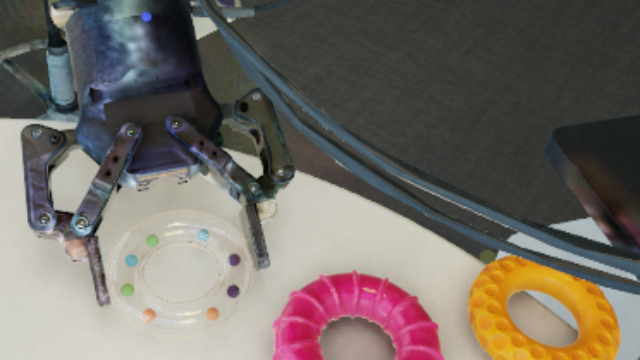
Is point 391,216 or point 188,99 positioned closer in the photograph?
point 188,99

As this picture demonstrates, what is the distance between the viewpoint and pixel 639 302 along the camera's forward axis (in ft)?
4.170

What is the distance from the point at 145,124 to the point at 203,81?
43 millimetres

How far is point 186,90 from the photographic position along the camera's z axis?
0.427 meters

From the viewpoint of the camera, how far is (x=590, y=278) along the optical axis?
0.817 feet

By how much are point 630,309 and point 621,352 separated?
0.313 ft

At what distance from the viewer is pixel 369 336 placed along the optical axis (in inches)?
17.01

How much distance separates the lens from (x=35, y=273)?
17.01 inches

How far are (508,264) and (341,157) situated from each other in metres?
0.223

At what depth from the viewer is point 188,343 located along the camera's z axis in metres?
0.413

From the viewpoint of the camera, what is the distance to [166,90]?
1.387 ft

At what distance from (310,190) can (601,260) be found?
11.72 inches

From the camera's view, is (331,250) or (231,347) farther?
(331,250)

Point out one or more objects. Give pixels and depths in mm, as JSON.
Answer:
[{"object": "orange ring", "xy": [516, 271], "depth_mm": 451}, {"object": "clear transparent ring", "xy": [131, 286], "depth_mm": 393}]

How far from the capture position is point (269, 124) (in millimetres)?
432

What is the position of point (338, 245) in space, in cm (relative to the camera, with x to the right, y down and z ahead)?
(1.2, 4.2, 47.6)

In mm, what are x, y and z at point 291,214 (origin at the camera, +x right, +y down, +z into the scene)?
(-19, 23, 490)
